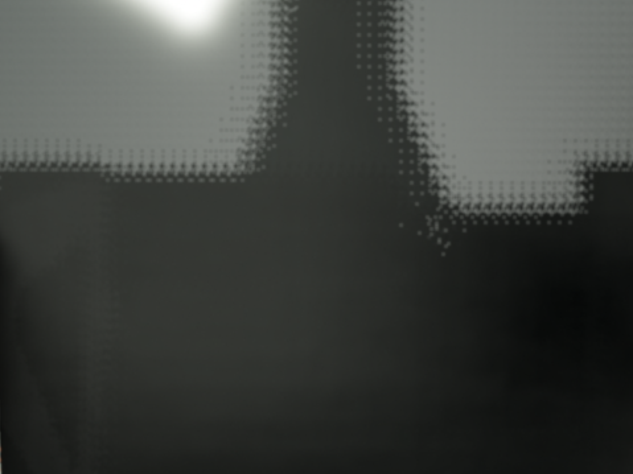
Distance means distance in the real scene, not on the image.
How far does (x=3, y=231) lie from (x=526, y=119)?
53 millimetres

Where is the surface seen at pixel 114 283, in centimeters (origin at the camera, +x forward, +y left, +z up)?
(9.9, 2.0, -0.5)

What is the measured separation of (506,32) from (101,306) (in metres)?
0.048

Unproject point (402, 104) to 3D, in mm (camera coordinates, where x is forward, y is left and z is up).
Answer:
(97, -8, 13)

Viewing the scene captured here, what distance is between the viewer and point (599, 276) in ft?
0.327

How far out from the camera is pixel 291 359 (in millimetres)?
100

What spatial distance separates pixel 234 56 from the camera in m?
0.096

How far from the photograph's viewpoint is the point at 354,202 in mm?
98

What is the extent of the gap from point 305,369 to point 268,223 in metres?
0.015

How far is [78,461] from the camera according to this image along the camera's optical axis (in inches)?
4.00

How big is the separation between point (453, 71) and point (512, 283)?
22 mm

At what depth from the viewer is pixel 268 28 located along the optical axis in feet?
0.315

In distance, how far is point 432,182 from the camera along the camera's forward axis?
98 mm

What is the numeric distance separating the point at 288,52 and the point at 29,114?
0.086ft

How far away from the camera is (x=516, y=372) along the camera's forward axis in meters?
0.101

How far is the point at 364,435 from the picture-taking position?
102 mm

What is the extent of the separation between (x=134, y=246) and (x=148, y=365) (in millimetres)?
12

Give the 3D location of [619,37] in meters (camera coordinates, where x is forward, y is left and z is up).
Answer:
(0.097, -0.029, 0.019)
